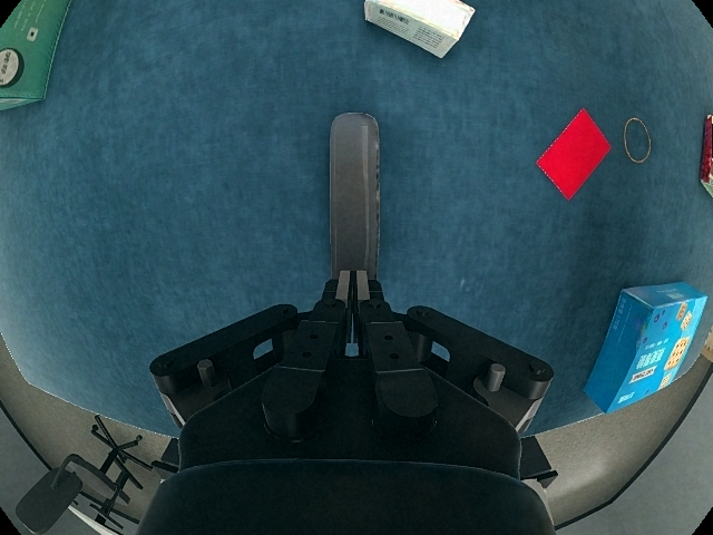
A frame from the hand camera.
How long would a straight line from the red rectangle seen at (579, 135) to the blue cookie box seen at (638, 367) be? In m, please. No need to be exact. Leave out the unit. 0.25
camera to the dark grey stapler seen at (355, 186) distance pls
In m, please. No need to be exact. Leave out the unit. 0.15
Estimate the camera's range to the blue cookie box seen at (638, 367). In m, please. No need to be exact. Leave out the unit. 0.20
